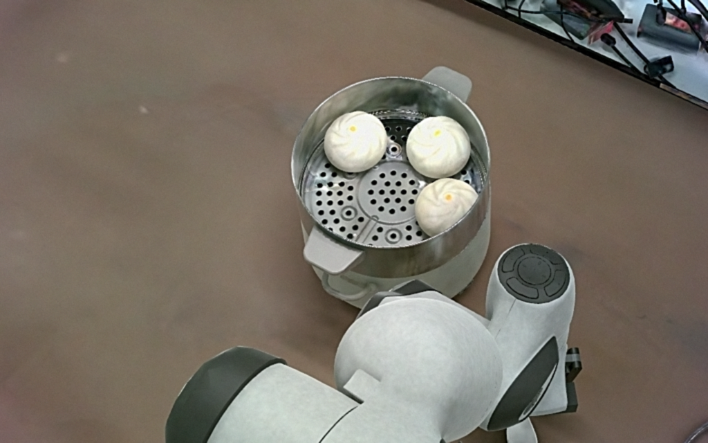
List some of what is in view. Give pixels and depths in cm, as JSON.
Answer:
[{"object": "large white bun", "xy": [365, 137], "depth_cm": 138.8}]

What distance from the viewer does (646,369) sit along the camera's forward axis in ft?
4.608

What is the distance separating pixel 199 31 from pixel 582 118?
0.591m

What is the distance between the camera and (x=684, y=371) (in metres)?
1.400

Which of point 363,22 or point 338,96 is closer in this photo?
point 338,96

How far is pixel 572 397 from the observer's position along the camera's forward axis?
3.866ft

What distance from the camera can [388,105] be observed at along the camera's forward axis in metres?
1.441

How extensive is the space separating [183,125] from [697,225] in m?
0.735

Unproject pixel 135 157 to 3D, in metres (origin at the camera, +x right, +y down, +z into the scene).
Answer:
(-0.314, -0.092, 1.606)

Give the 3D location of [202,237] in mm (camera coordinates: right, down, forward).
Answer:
(-209, 21, 1538)

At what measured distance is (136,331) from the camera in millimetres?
1479

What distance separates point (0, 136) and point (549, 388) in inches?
36.19

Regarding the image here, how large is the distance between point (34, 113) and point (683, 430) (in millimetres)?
1013

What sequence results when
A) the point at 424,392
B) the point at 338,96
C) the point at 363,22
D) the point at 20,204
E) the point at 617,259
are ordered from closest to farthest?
the point at 424,392, the point at 338,96, the point at 617,259, the point at 20,204, the point at 363,22

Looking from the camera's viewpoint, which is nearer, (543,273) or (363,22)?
(543,273)

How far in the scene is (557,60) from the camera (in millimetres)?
1632

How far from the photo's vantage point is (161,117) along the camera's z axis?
163.5 cm

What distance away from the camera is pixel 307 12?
1.706m
